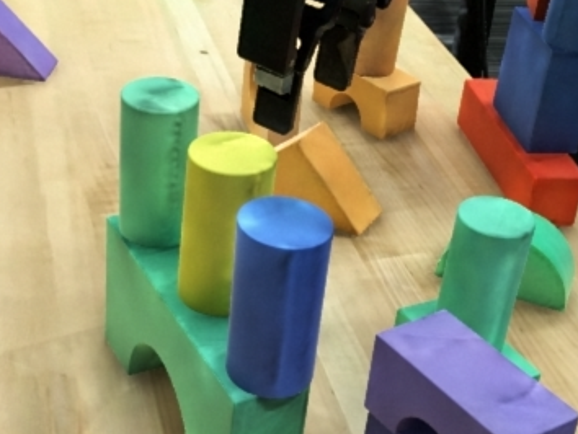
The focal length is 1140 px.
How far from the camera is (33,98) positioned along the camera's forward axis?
843mm

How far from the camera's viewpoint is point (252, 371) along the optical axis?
0.461 meters

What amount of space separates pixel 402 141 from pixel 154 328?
359 millimetres

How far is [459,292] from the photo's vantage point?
0.550 meters

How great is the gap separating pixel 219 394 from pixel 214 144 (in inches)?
4.20

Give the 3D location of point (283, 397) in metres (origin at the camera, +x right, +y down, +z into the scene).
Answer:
(-0.002, 0.074, 0.467)

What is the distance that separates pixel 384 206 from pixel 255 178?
0.967 ft

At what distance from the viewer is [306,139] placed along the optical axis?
2.370ft

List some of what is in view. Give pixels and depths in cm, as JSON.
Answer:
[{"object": "small purple arch block", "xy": [513, 416], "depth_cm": 41.2}, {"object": "blue cylinder block", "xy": [294, 247], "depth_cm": 42.9}, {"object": "long red block", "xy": [546, 186], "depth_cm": 74.1}]

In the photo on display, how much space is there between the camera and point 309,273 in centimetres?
43.7

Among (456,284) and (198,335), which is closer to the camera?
(198,335)

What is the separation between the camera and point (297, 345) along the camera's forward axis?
0.454 m

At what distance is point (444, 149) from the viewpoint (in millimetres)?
841

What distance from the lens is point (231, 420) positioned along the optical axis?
0.469 meters

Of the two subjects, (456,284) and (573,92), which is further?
(573,92)

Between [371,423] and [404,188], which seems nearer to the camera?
[371,423]

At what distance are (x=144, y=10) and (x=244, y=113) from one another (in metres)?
0.216

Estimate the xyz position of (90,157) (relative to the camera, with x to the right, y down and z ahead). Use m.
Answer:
(-0.135, -0.040, 0.778)
